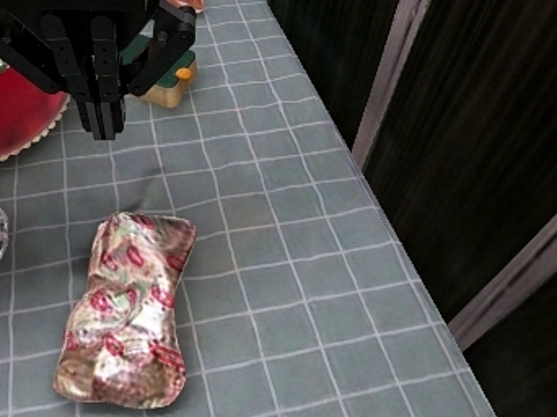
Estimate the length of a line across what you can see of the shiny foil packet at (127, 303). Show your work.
Real size ≈ 14.7 cm
Opposite edges: (116, 403), (138, 213)
Size in pixels = sqrt((138 - 116)^2 + (403 - 213)^2) = 191 px
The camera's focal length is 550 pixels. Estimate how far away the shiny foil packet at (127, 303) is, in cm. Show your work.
Depth = focal length * real size / size in pixels = 550 * 14.7 / 191 = 42.3 cm
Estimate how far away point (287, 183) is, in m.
0.54
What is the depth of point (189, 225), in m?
0.47
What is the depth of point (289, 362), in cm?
42.8
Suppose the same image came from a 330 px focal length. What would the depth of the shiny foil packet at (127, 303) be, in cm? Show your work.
Depth = focal length * real size / size in pixels = 330 * 14.7 / 191 = 25.4 cm
